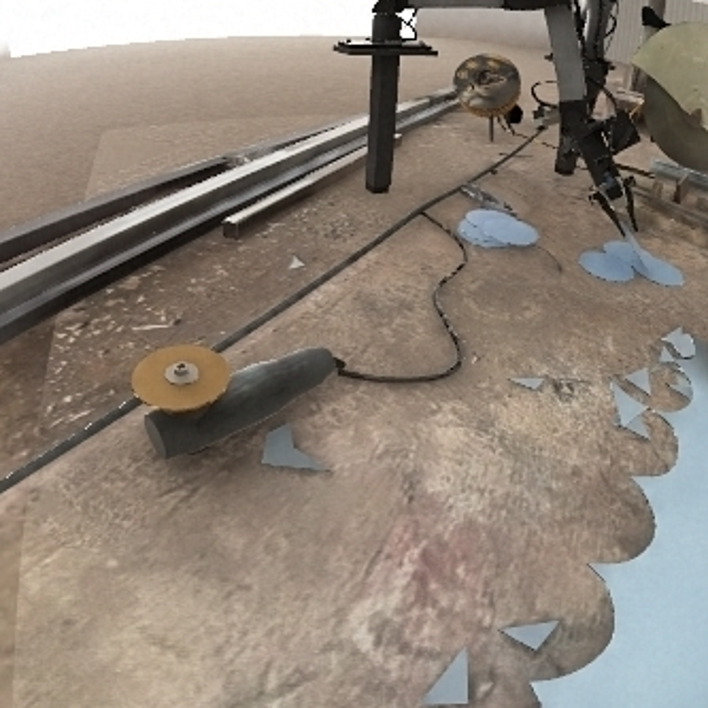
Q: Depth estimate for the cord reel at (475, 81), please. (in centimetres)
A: around 166cm
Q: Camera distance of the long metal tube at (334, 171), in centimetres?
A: around 122cm
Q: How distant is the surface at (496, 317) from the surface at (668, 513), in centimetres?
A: around 44cm
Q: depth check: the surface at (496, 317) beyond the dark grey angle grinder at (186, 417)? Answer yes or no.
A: yes
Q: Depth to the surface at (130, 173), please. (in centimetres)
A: around 124cm
